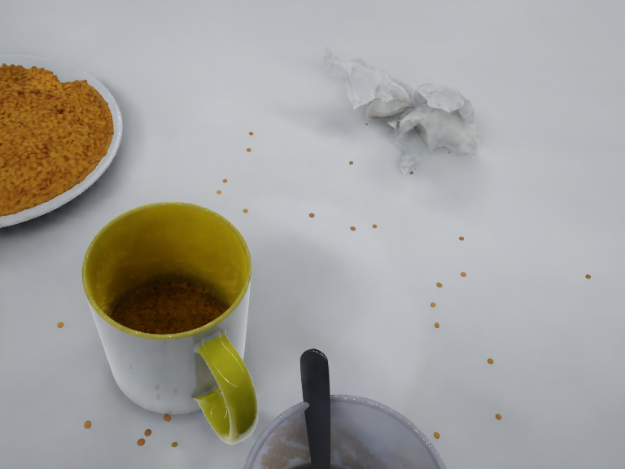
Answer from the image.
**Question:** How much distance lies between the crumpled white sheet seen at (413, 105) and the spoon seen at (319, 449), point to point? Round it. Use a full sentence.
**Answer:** The distance of the crumpled white sheet seen at (413, 105) from the spoon seen at (319, 449) is about 34cm.

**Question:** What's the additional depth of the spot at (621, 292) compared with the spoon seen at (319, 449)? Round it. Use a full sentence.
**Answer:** The depth of the spot at (621, 292) minus the depth of the spoon seen at (319, 449) comes out to 18cm.

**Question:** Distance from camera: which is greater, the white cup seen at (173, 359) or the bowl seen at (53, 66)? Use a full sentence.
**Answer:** Comparing the bowl seen at (53, 66) and the white cup seen at (173, 359), the more distant object is the bowl.

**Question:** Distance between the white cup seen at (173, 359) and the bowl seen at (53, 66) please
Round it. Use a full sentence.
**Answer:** As the crow flies, the white cup seen at (173, 359) to the bowl seen at (53, 66) is 32cm.

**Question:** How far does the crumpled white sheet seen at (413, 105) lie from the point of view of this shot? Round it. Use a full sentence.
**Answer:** In camera coordinates, the crumpled white sheet seen at (413, 105) has a depth of 50cm.

